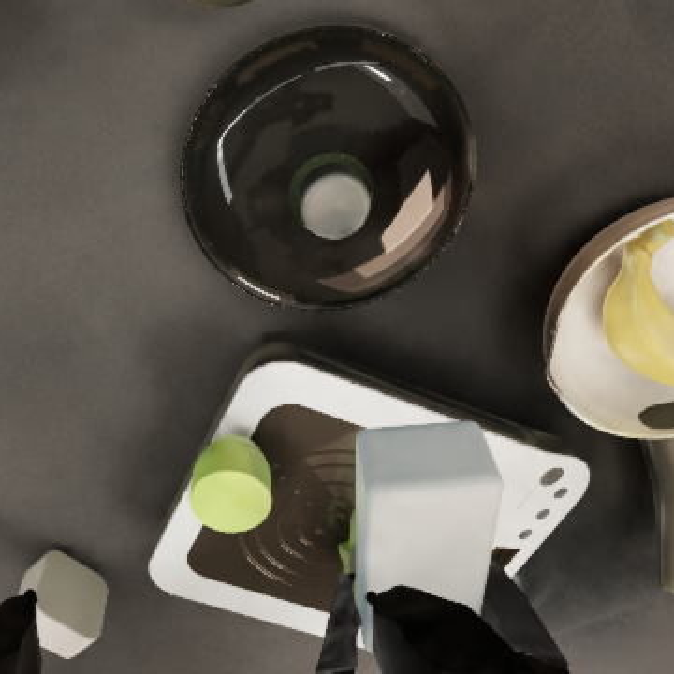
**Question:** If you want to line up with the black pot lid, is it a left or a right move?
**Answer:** Right.

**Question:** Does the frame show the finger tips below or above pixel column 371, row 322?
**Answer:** Below.

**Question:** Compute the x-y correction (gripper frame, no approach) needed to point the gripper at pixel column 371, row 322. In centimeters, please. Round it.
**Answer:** Right 7cm, down 2cm.

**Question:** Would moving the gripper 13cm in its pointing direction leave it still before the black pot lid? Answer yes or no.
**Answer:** Yes.

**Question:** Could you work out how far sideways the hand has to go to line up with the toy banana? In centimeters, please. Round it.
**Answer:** Right 18cm.

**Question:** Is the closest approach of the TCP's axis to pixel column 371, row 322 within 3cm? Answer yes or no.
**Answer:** No.

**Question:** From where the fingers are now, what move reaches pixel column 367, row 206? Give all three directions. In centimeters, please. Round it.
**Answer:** Right 5cm, up 4cm, forward 17cm.

